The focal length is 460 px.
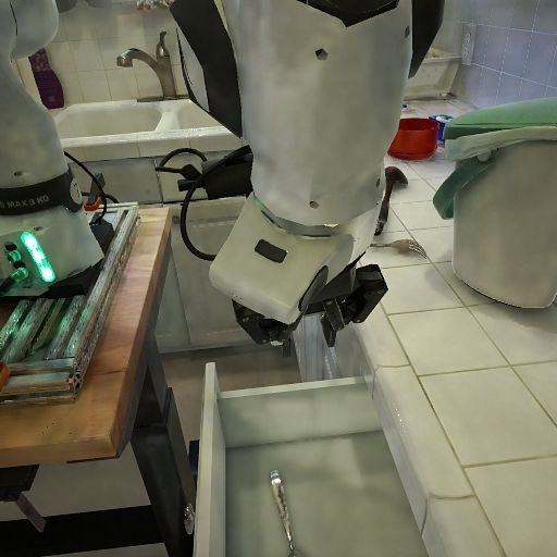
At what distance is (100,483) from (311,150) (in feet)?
4.953

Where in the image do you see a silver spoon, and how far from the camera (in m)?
(282,505), 0.568 m

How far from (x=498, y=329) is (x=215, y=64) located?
460mm

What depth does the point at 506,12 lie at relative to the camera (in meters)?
1.257

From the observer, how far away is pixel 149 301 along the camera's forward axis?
2.405 ft

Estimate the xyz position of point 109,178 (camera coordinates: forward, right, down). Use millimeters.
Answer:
(1450, -532, -313)

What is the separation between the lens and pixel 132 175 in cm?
145.2

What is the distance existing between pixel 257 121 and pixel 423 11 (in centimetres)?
14.3

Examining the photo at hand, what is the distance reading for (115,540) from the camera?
1.067m

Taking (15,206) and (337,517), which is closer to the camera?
(337,517)

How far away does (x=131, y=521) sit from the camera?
1.096 metres

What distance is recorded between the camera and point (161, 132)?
1437 mm

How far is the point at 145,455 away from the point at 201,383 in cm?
88.0

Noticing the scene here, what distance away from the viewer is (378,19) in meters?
0.193

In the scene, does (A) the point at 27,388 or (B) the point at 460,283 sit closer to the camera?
(A) the point at 27,388

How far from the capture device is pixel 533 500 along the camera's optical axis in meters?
0.372

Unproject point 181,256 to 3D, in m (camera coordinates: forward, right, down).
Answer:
(1.596, -0.337, -0.077)

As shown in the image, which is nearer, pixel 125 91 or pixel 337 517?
pixel 337 517
